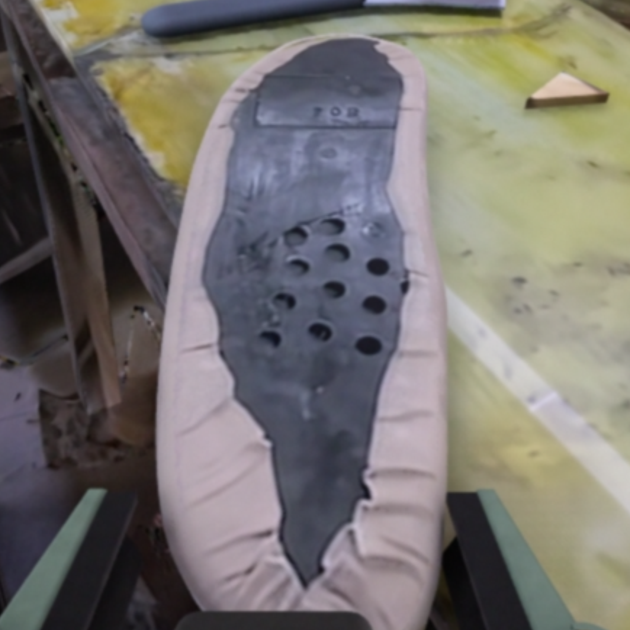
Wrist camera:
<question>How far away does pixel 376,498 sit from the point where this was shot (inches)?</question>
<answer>7.0</answer>
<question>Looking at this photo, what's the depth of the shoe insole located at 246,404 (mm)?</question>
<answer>195</answer>
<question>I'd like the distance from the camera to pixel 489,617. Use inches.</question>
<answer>5.3</answer>
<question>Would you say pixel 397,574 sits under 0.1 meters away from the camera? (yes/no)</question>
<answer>No.</answer>
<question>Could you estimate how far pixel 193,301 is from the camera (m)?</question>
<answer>0.220</answer>
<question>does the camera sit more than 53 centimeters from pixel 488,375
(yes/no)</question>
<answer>No.</answer>
